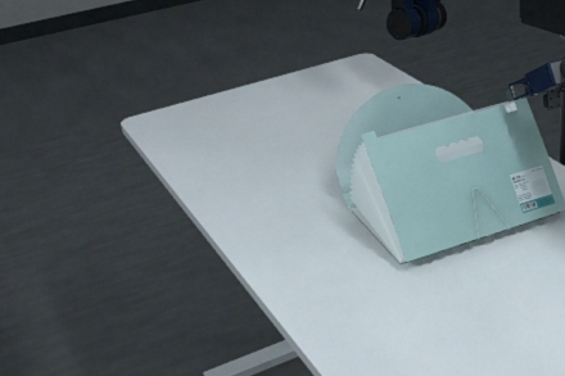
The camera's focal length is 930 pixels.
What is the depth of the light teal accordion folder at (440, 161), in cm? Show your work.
Physical size ≈ 40.4 cm
Opposite edges: (342, 194), (537, 129)
Apparent size = √((537 - 342)² + (194 - 129)²) = 206 px
Depth = focal length × physical size / apparent size = 930 × 40.4 / 206 = 182.4 cm
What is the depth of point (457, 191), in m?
1.68
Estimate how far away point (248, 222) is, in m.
1.83
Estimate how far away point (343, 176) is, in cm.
185.8
